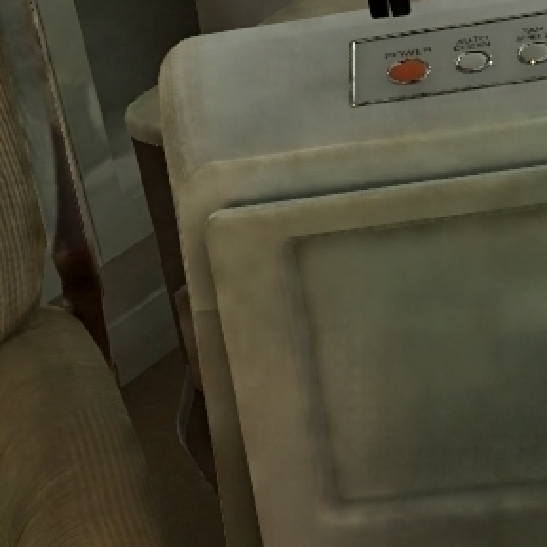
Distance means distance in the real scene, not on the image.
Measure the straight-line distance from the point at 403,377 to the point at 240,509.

About 0.10 metres

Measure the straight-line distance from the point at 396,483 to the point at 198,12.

About 1.90 metres

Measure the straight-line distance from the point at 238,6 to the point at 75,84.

About 0.53 metres

